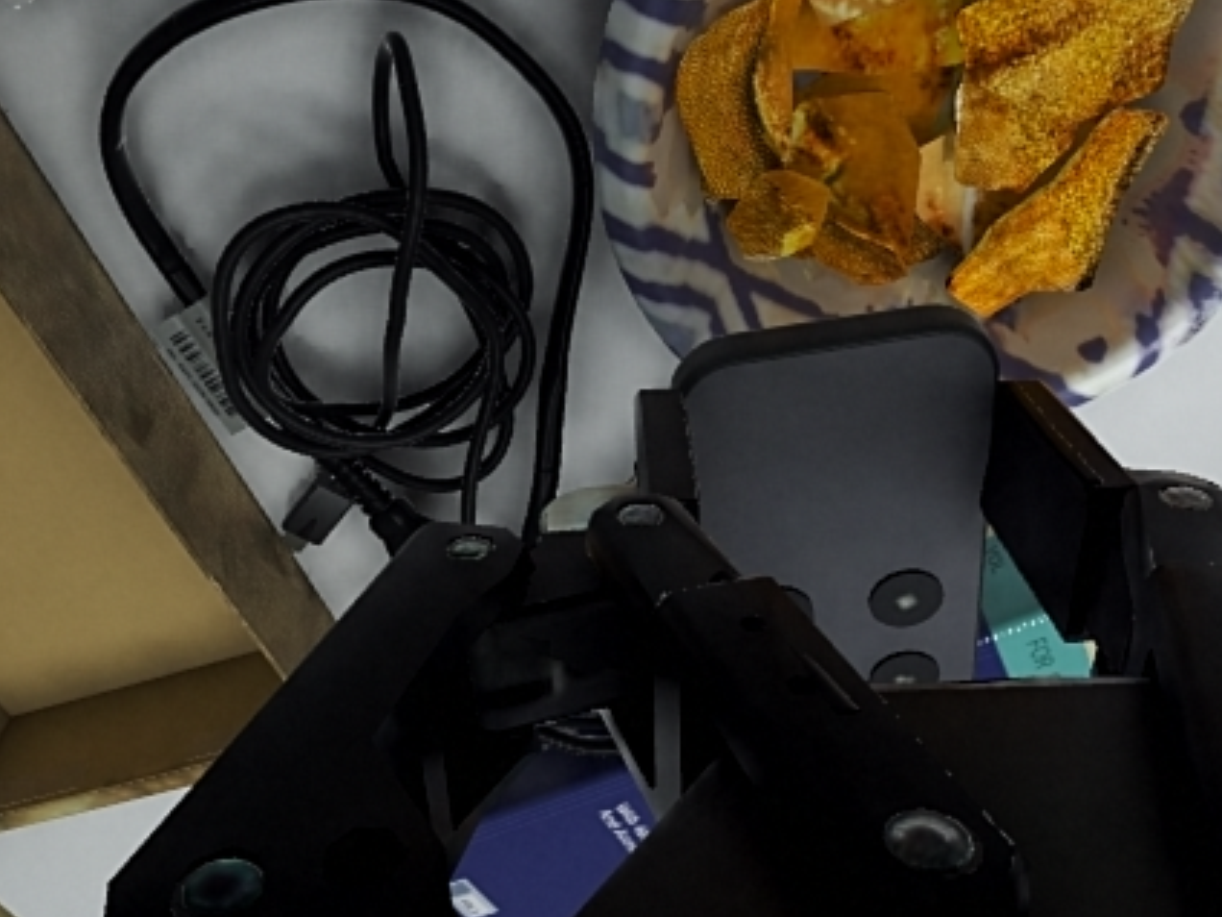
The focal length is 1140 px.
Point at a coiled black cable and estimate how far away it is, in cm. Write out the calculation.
Location: (237, 327)
Opposite edges: (270, 210), (530, 319)
Size in the image = sqrt((530 - 270)^2 + (319 - 210)^2) = 282 px
Real size: about 6.5 cm
Depth = focal length * real size / size in the image = 1140 * 6.5 / 282 = 26.3 cm
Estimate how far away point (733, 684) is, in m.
0.090
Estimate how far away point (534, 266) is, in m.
0.280
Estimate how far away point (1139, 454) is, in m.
0.321
